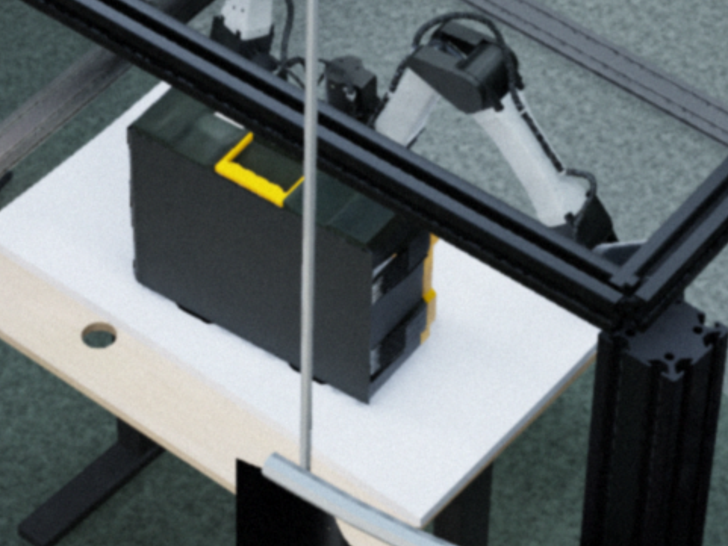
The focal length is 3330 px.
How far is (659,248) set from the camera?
278.6cm

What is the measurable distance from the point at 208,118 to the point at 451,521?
0.677 meters

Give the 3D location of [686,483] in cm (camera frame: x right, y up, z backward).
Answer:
(27.8, -18.2, -287.4)

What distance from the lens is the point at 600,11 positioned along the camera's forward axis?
590.9 cm

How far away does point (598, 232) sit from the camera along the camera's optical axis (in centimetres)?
454.8

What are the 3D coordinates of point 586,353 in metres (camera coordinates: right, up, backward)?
(0.305, -0.110, -4.569)

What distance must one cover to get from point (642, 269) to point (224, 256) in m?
1.739

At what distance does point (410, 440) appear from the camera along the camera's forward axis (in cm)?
445.4

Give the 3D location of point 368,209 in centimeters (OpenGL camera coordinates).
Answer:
(0.6, 8.2, -430.6)

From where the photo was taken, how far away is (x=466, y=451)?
444.3cm

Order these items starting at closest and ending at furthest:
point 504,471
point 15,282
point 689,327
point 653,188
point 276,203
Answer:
point 689,327 < point 276,203 < point 15,282 < point 504,471 < point 653,188

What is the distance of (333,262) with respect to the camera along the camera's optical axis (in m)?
4.329

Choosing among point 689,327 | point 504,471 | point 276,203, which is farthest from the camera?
point 504,471

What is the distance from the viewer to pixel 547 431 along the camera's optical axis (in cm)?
522.8

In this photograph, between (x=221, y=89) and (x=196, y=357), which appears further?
(x=196, y=357)

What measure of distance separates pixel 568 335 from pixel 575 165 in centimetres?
108.5

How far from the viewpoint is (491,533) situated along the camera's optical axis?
5.086 meters

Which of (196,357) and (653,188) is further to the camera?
(653,188)

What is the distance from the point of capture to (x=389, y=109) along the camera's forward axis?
4.616 metres

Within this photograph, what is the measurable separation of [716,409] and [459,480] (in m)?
1.582

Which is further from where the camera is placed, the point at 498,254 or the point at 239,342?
the point at 239,342

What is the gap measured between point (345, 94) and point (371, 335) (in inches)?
16.91

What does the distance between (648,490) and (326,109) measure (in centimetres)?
43.2
